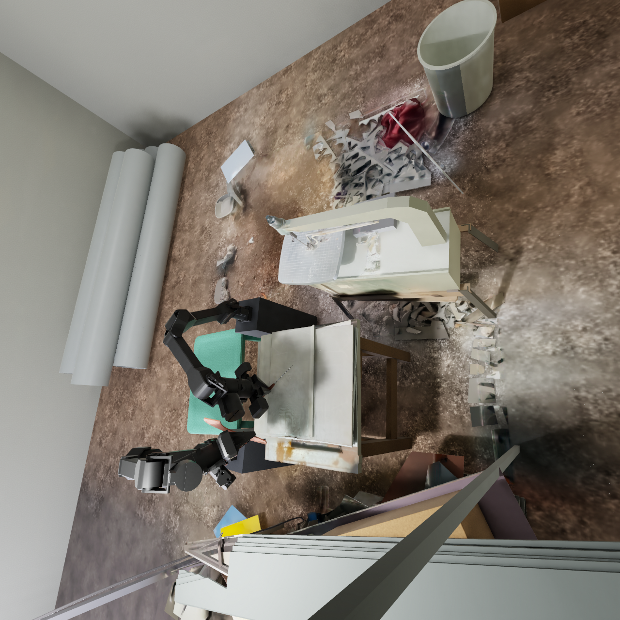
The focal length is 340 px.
How far is the bucket at <469, 52> away from the point at <403, 162>? I need it in centimetres. Round it. -> 50 cm
In this picture, how far from the camera is the large grey sheet at <335, 373>? I need it in centimetres. Round it. -> 104 cm or so.
How far away does the bucket at <469, 52> sit from the point where this was shot? I need it in centimetres. Round it. -> 146 cm, roughly.
Quick one: how much further out is the dark grey offcut at <479, 413> than the point at <370, 548>? I need it in centimetres. Round it. -> Estimated 58 cm.
What's the camera depth reading for the point at <149, 244>? I need it in centimetres. Round it. -> Estimated at 253 cm.
How far into the scene is the point at <306, 258>, counting from the camera? I need it in centimetres. Round it. -> 116 cm, roughly.
Is the point at <222, 411> more remote from the camera than the point at <553, 612>? -> yes
Could you work out the distance between the point at <306, 258> and the dark grey offcut at <479, 413>? I need it in centimetres. Round it. -> Straight line: 82 cm.
